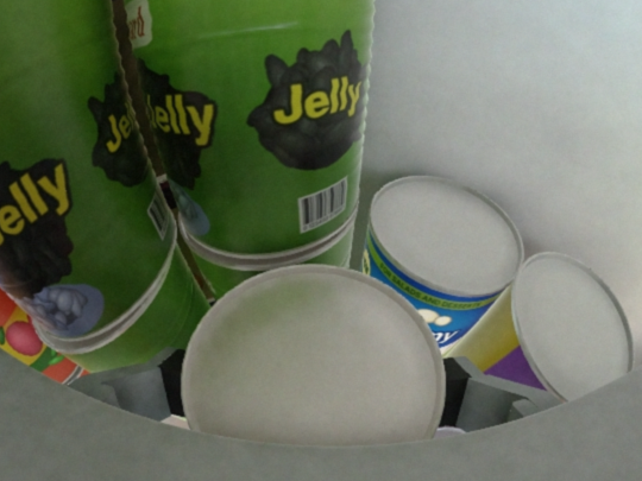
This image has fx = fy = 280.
Do you think pixel <382, 260> or pixel <382, 128> is closer to the camera?
pixel <382, 260>

Depth estimate for pixel <265, 409>, please. Answer in inches. Leave out the unit.
2.5

Is pixel <111, 415> nearer the camera than pixel <144, 159>, or is it the reverse?
pixel <111, 415>

Where along the depth axis is pixel <567, 42>, counting from the camera, in inches? Leave out the unit.
2.5

Calculate the distance from pixel <382, 128> to pixel <111, 415>. Answer in inches. Leave out the unit.
6.1

1.4 inches: is pixel <208, 164> farther than that from the camera?
yes

Not the pixel distance, the real one: how far is pixel <208, 164> from pixel <382, 260>, in inches? Leave out the unit.
2.8

